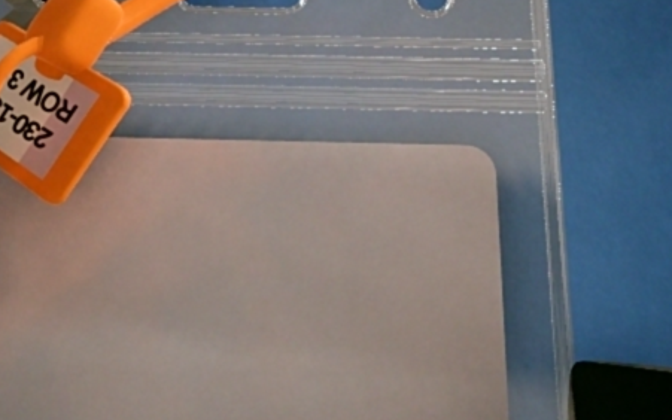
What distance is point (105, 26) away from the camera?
2.28 inches

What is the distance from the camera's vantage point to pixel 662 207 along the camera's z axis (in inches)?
4.27

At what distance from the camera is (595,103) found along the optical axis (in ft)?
0.349

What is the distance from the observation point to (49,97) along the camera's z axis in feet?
0.193

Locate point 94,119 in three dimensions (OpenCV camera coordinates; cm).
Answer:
(-2.1, -0.8, 5.7)

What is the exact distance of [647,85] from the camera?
0.352ft

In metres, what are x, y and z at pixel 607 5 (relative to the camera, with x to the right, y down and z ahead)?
(0.041, -0.032, 0.106)

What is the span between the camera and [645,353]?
109mm

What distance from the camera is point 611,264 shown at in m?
0.108

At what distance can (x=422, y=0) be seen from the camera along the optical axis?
10.2cm

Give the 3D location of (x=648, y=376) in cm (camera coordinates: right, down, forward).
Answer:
(2.4, 1.2, 5.6)

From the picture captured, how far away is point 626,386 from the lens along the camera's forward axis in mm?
59
